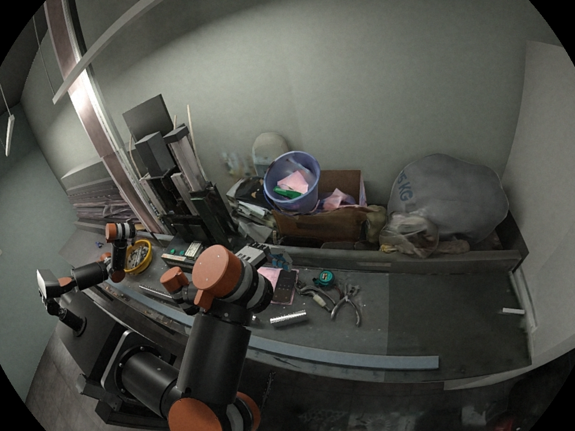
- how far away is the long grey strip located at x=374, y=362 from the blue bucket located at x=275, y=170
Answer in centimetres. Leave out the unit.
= 78.6
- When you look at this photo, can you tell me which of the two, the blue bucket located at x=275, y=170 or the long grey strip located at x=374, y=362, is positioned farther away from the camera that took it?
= blue bucket
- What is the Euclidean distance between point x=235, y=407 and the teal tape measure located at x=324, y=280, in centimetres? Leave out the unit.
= 55.5
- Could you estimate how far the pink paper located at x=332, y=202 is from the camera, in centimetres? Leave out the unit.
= 78.3
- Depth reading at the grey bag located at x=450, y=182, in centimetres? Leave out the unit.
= 64.0
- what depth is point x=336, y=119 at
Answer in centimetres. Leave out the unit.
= 85.5
